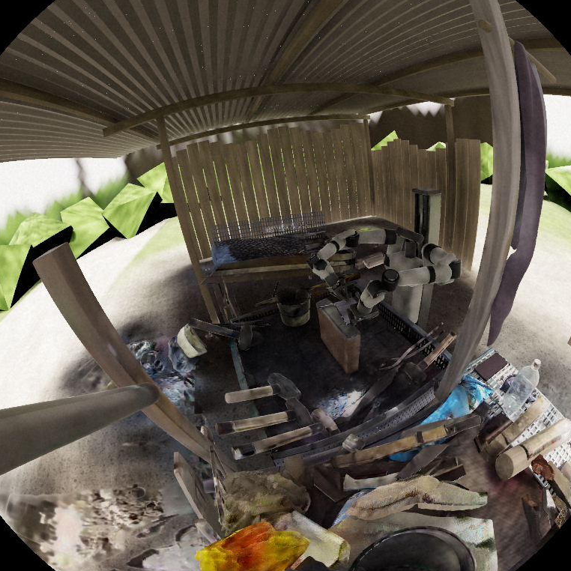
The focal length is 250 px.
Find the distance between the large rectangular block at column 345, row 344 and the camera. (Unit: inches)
Around 41.3 in.
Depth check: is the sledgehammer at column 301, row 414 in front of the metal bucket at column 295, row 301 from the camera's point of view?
Yes.
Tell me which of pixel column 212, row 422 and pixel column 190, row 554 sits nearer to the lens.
That's pixel column 190, row 554.
